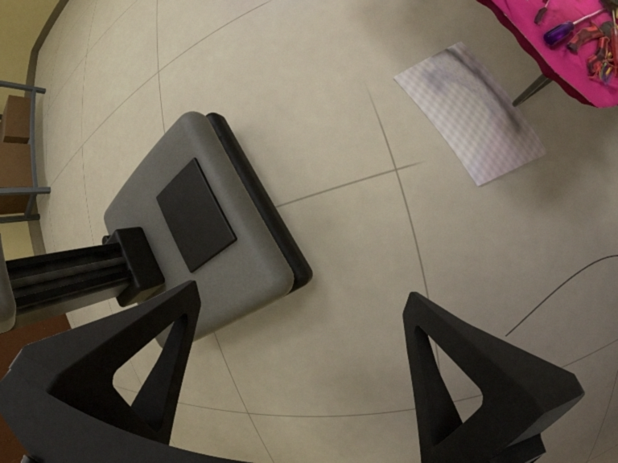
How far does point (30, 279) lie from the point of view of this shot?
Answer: About 29.4 cm
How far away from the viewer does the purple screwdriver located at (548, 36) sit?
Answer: About 19.7 cm
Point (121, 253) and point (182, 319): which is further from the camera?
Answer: Point (121, 253)
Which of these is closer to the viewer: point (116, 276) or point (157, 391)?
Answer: Point (157, 391)
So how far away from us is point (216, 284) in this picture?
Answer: About 53.7 cm
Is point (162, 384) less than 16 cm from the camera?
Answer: Yes
